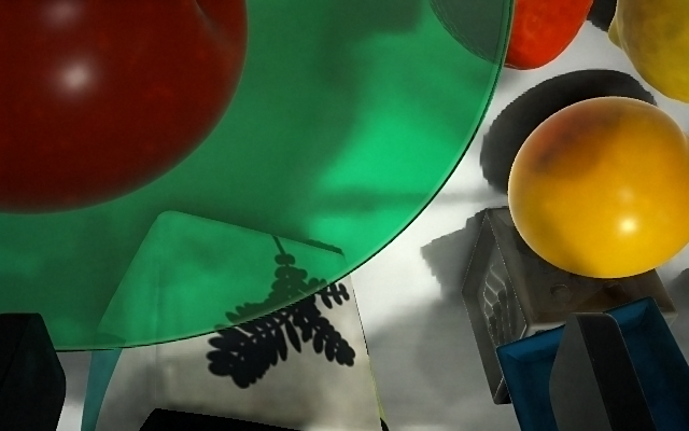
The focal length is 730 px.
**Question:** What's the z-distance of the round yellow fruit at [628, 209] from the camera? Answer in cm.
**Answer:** It's about 21.0cm away.

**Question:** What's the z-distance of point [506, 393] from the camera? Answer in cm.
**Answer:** It's about 27.7cm away.

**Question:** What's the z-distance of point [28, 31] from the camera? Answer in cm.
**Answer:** It's about 11.6cm away.

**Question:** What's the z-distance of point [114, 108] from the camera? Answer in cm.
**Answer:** It's about 12.5cm away.

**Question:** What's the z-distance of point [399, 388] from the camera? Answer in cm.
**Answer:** It's about 37.6cm away.

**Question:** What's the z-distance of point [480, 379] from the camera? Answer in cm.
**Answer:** It's about 38.2cm away.

